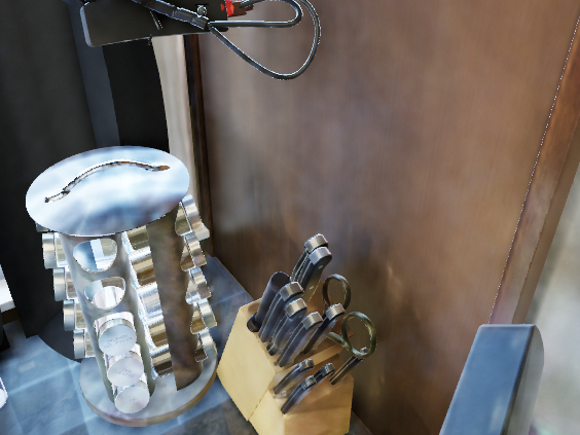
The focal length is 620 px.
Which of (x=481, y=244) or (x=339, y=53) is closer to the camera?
(x=481, y=244)

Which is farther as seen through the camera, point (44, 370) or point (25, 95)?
point (44, 370)

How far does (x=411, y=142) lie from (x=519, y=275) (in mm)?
155

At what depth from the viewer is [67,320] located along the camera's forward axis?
32.16 inches

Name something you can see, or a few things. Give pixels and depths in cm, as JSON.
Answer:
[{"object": "utensil", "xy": [351, 363], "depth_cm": 69.0}, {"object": "kitchen shears", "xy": [345, 338], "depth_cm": 67.5}]

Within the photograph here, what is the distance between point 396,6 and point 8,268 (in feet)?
2.179

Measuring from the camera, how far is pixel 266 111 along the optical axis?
0.790 m

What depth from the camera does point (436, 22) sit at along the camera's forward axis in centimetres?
49.9

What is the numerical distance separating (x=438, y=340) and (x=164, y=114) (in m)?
0.454

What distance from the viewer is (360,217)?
68.7 cm

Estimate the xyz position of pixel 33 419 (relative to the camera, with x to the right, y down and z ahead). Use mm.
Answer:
(-350, 276, 851)

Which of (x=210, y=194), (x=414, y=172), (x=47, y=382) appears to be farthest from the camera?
(x=210, y=194)

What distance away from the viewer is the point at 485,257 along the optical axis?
1.768ft

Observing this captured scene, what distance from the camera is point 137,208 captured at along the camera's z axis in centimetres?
66.7

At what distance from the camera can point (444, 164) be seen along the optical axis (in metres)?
0.545

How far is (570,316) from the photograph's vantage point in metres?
0.519

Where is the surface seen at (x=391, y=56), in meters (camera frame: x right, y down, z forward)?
(0.092, -0.147, 0.558)

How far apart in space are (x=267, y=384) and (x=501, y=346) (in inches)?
16.39
